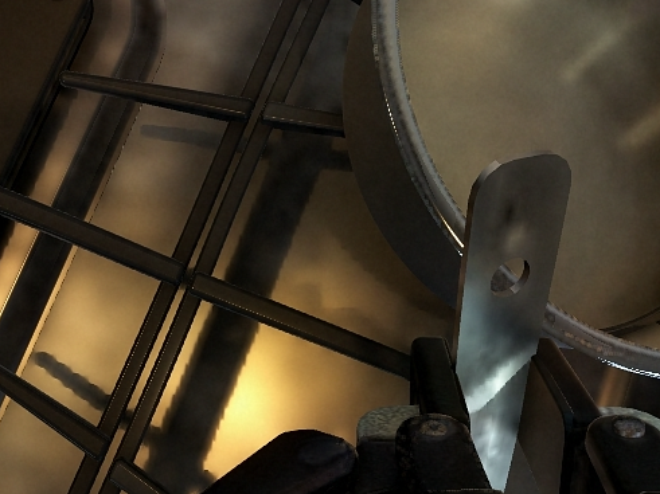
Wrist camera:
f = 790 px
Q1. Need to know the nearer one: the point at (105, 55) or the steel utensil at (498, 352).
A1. The steel utensil at (498, 352).

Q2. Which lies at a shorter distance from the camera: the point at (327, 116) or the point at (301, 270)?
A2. The point at (327, 116).

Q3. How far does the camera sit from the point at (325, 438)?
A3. Roughly 12.0 centimeters.

